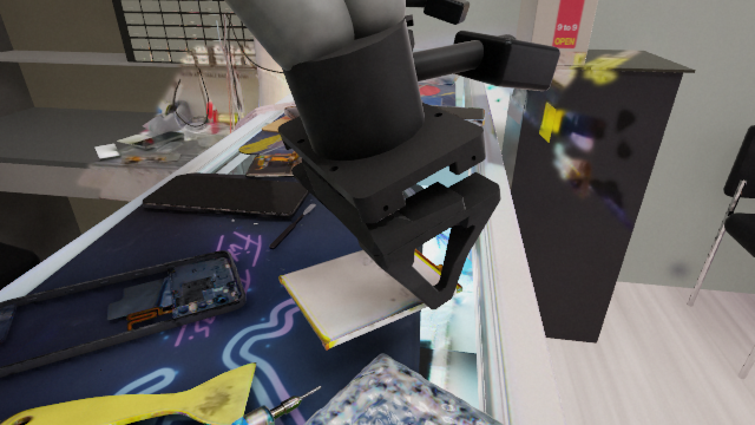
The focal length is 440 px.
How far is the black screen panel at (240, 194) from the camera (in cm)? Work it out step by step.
Actual span ≈ 16.1 cm
Edge pixels: (157, 189), (301, 198)
Span in the image = √((301 - 157)² + (198 - 189)²) = 144 px
Depth = focal length × actual span / span in the image = 440 × 16.1 / 144 = 49.2 cm
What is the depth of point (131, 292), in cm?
32.8
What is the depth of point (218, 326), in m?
0.300
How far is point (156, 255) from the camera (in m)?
0.377
